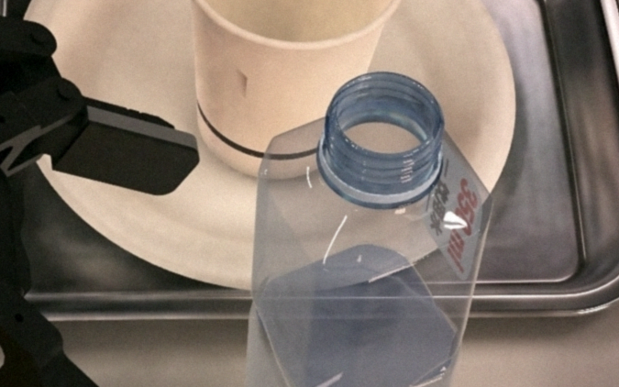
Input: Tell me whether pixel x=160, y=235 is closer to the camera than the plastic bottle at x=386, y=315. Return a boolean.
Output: false
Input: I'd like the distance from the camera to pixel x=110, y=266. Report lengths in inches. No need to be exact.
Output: approximately 27 inches
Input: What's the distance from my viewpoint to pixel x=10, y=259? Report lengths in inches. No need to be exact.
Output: approximately 19 inches
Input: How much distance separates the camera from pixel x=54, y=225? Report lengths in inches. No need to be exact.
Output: approximately 27 inches
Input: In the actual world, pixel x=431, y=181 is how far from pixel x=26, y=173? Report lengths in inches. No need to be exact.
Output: approximately 9 inches
